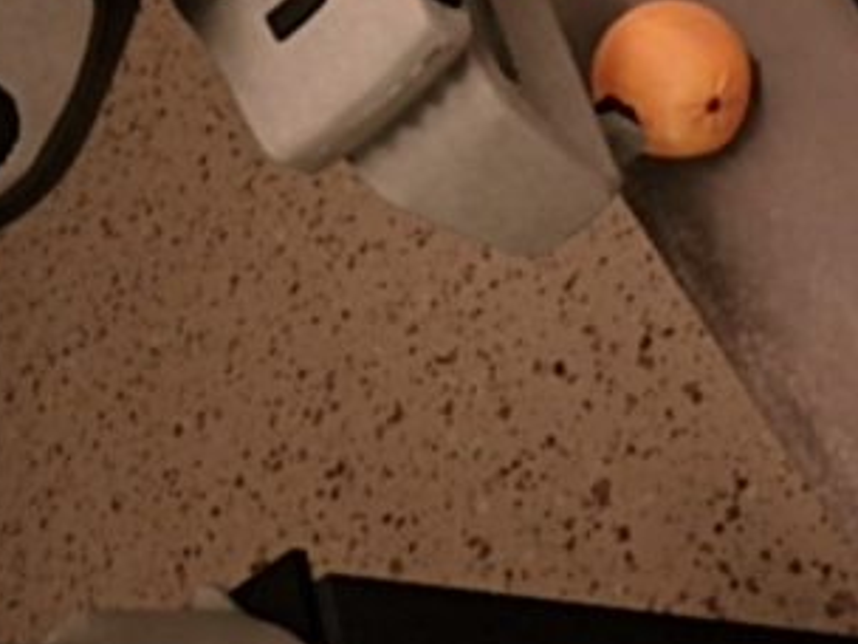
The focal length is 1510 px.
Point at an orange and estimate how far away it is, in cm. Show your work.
Position in the image: (690, 55)
Opposite edges: (621, 19), (730, 135)
Apparent size = √((730 − 621)² + (135 − 19)²) = 159 px
Actual size ≈ 5.8 cm
Depth = focal length × actual size / apparent size = 1510 × 5.8 / 159 = 55.1 cm
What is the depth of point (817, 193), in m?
0.543
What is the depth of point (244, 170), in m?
2.217
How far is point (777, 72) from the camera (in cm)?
56.9
